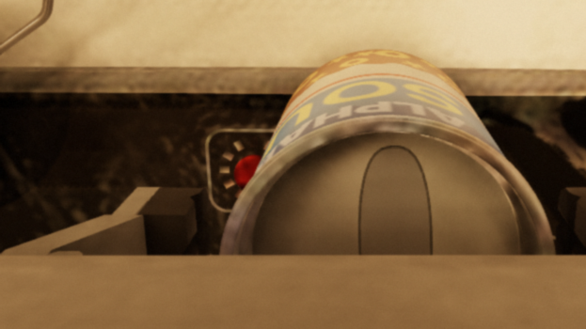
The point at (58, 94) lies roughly 12 cm from the fingertips.
